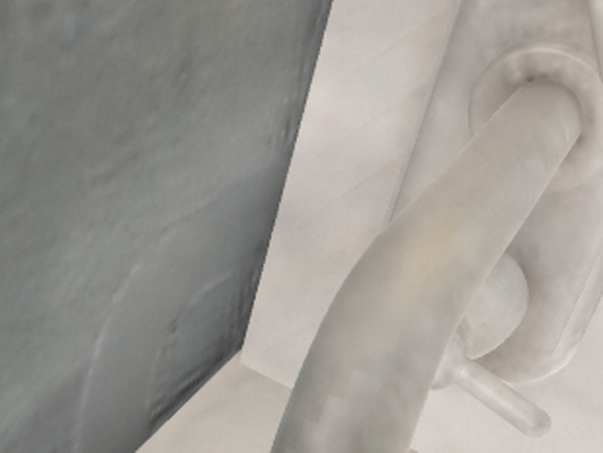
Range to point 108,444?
26.4cm
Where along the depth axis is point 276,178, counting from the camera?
30.0cm
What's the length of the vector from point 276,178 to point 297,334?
5.2cm
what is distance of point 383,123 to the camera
28.2cm
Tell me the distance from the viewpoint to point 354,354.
13.8cm
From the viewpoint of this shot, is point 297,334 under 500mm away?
Yes
